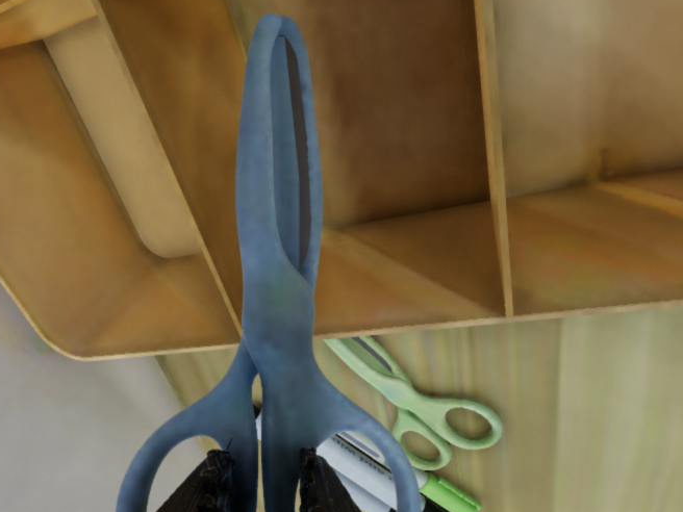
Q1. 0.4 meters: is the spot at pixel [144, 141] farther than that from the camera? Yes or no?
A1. No

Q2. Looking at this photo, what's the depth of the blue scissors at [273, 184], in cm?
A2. Approx. 10.9 centimeters

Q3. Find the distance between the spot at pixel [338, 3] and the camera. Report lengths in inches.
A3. Approx. 7.3 inches

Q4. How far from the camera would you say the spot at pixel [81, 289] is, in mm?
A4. Approx. 199 millimeters

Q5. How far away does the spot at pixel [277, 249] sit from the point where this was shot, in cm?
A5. Approx. 10.3 centimeters

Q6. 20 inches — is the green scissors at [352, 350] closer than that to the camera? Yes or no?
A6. Yes

